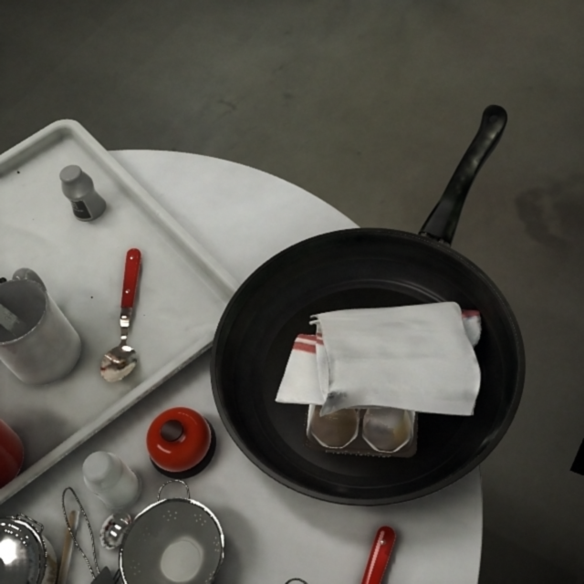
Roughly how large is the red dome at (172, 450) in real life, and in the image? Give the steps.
Real size ≈ 7.2 cm
Opposite edges: (155, 468), (205, 418)
Size in pixels = √((205 - 155)² + (468 - 418)²) = 71 px
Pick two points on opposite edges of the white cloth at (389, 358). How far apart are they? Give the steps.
Real size ≈ 17.7 cm
Opposite edges: (288, 360), (477, 358)
Size in pixels = √((477 - 288)² + (360 - 358)²) = 189 px
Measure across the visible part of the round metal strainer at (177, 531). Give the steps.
Real size ≈ 9.0 cm
Opposite edges: (126, 531), (222, 531)
Size in pixels = 222 - 126 = 96 px
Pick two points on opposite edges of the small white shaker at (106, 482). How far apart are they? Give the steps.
Real size ≈ 3.8 cm
Opposite edges: (95, 494), (125, 465)
Size in pixels = √((125 - 95)² + (494 - 465)²) = 42 px
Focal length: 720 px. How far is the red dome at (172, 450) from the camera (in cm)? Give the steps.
Depth = focal length × real size / size in pixels = 720 × 7.2 / 71 = 73.0 cm
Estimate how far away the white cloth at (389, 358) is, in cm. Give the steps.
Depth = focal length × real size / size in pixels = 720 × 17.7 / 189 = 67.4 cm
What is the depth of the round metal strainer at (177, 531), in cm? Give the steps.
Depth = focal length × real size / size in pixels = 720 × 9.0 / 96 = 67.5 cm
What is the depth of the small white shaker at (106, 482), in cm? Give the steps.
Depth = focal length × real size / size in pixels = 720 × 3.8 / 42 = 65.1 cm
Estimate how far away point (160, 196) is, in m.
0.941
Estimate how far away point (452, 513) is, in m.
0.672
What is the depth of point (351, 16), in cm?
225.8
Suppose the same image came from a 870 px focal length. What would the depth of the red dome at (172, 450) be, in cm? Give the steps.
Depth = focal length × real size / size in pixels = 870 × 7.2 / 71 = 88.2 cm
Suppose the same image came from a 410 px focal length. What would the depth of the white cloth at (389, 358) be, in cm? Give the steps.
Depth = focal length × real size / size in pixels = 410 × 17.7 / 189 = 38.4 cm
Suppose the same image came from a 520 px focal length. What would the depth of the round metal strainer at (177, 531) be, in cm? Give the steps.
Depth = focal length × real size / size in pixels = 520 × 9.0 / 96 = 48.8 cm
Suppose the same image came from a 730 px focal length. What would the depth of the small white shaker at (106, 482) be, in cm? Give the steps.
Depth = focal length × real size / size in pixels = 730 × 3.8 / 42 = 66.0 cm
